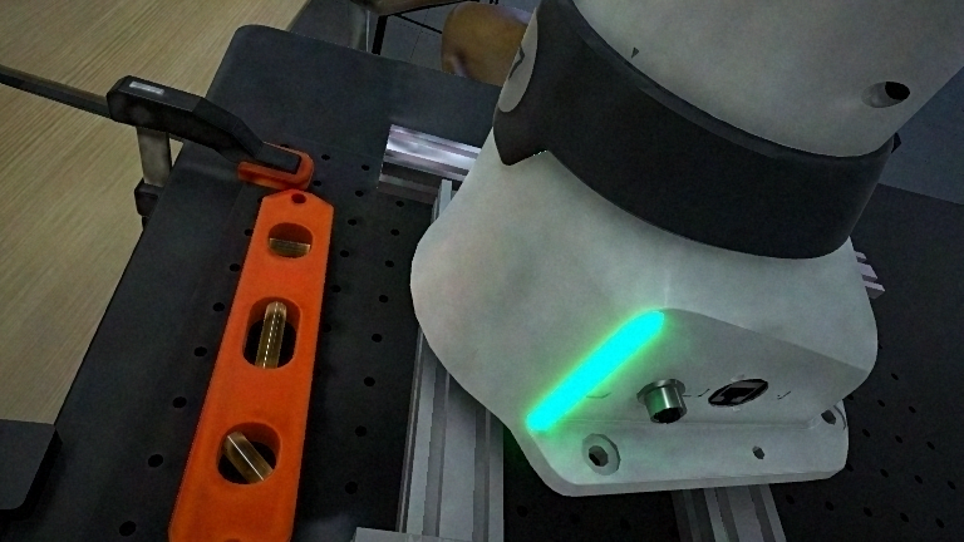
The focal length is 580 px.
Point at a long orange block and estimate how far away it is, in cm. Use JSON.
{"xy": [294, 215], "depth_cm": 30.4}
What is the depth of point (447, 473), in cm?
23.3
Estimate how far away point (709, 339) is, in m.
0.193
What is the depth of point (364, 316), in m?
0.299
